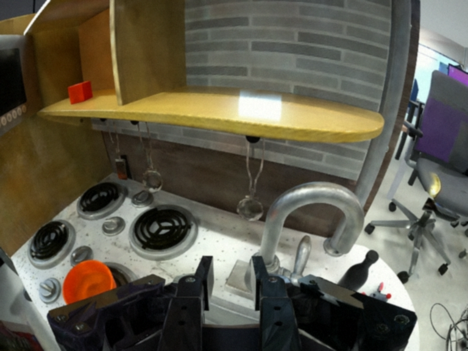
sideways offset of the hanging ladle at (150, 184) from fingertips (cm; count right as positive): -16.0
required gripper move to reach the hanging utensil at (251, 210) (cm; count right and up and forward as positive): (2.9, 1.8, 17.4)
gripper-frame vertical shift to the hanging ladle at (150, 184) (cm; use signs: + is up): 5.7
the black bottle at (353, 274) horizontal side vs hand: right
